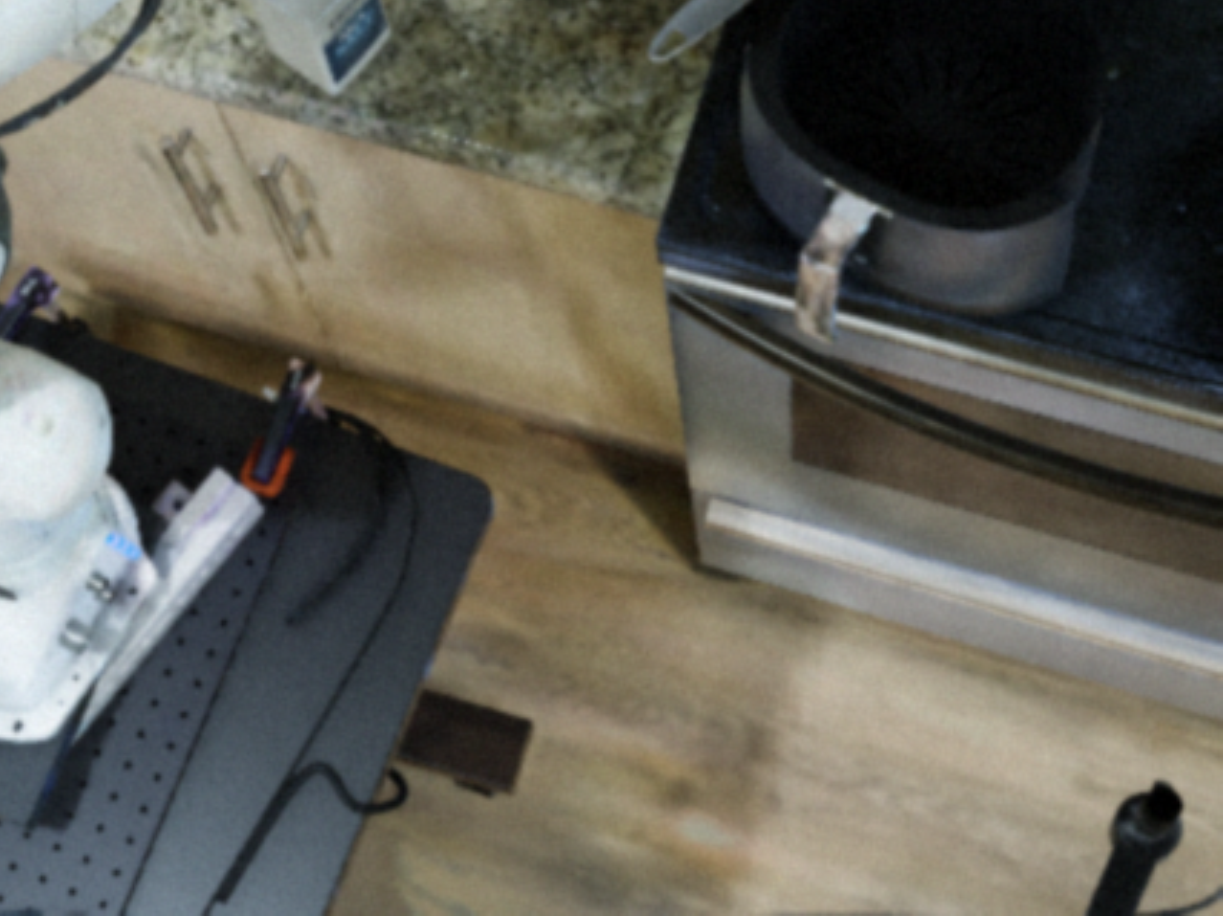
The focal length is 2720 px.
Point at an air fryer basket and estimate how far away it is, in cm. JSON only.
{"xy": [971, 279], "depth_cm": 185.2}
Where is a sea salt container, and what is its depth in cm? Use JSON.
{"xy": [340, 4], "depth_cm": 202.7}
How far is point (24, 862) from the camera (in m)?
2.049
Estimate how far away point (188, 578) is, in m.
2.068
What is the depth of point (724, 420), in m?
2.321
